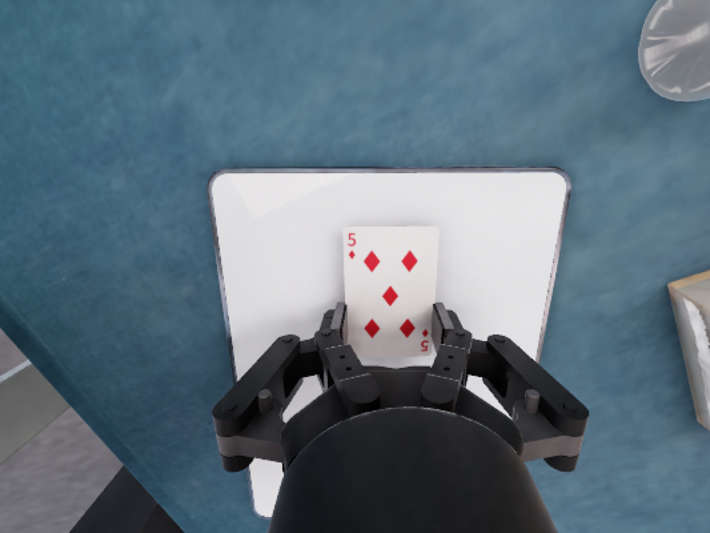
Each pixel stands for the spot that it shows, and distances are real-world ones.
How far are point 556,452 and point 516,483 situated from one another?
61 mm

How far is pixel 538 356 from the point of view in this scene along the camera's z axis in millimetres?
239

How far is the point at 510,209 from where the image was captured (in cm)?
20.8

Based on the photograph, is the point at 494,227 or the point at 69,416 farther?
the point at 69,416

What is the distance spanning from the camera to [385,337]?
0.218 meters

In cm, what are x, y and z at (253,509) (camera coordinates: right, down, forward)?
(-8.6, 20.8, 30.3)

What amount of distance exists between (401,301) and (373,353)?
4.0cm

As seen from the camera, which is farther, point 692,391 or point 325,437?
point 692,391

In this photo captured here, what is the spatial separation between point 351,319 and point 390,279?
0.119ft

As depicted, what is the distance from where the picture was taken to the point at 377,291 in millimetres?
207

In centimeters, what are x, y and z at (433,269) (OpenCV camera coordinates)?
(4.7, 0.2, 20.3)

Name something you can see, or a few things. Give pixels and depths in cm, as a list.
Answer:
- playing card (390, 263): 20.1 cm

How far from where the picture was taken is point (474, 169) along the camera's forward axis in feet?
0.662

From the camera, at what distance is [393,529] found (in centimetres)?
6.1

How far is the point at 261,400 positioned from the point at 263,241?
0.116 metres

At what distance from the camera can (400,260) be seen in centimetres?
20.0

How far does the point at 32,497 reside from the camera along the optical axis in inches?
53.99

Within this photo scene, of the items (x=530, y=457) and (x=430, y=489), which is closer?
(x=430, y=489)
